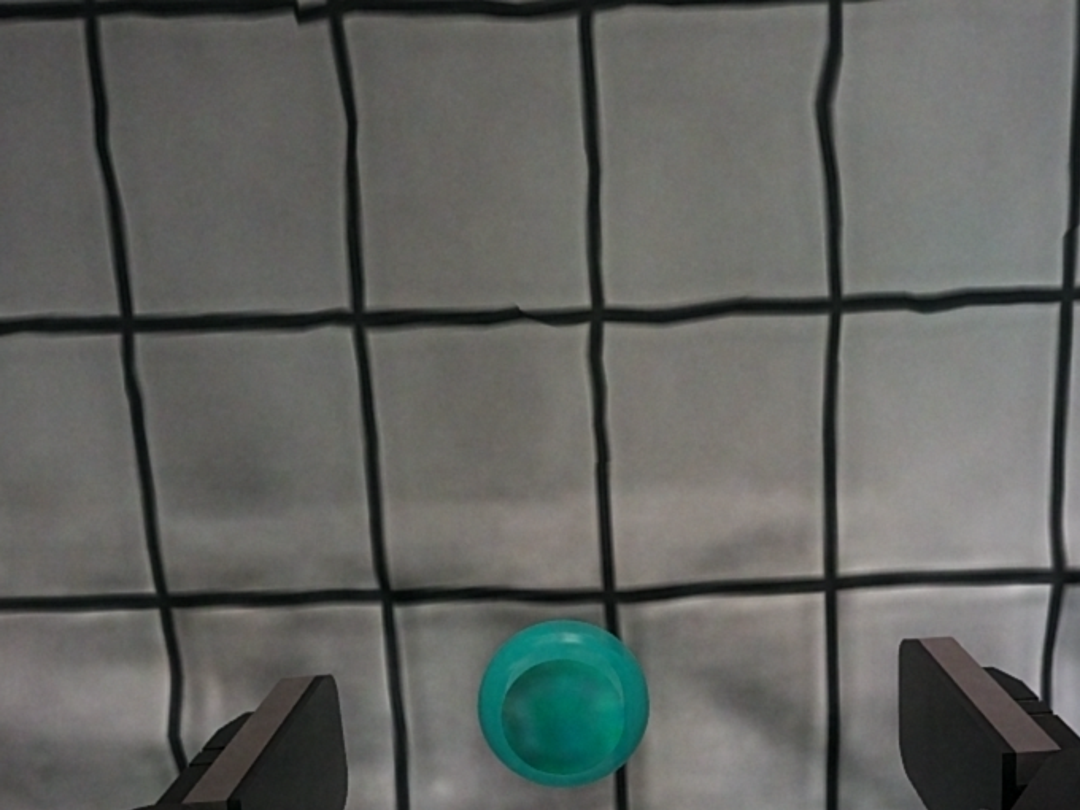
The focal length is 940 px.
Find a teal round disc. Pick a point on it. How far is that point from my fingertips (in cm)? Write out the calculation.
Where the fingertips would meet: at (619, 697), depth ≈ 14.9 cm
Teal round disc: at (545, 688), depth ≈ 15.3 cm
Forward = object depth - fingertip depth = 15.3 - 14.9 = 0.4 cm
Right of the fingertips ≈ -1.2 cm
Down from the fingertips ≈ 0.0 cm
Straight-line distance = √(forward² + right² + down²) = √(0.4² + (-1.2)² + 0.0²) = 1.3 cm
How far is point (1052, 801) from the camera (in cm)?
9.3
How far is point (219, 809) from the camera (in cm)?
10.5
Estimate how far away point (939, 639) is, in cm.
13.6
